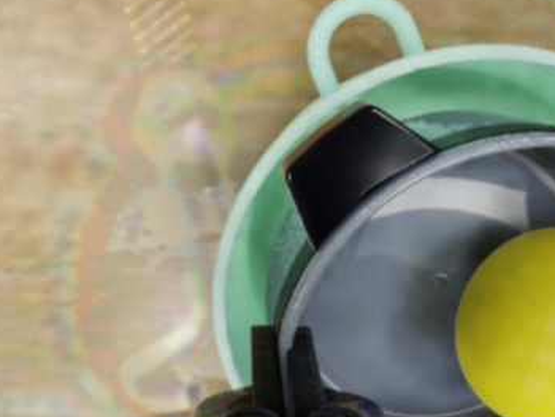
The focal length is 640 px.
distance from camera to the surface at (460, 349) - 199 millimetres
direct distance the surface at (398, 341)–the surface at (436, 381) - 21 millimetres
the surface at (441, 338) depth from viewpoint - 226 millimetres
